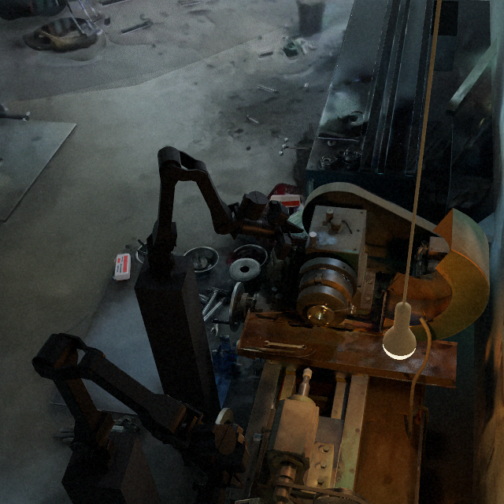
Edge to edge, the lathe chuck near (316, 291) spans 0.6 ft.
The depth of the lathe chuck near (316, 291) is 6.3 ft.
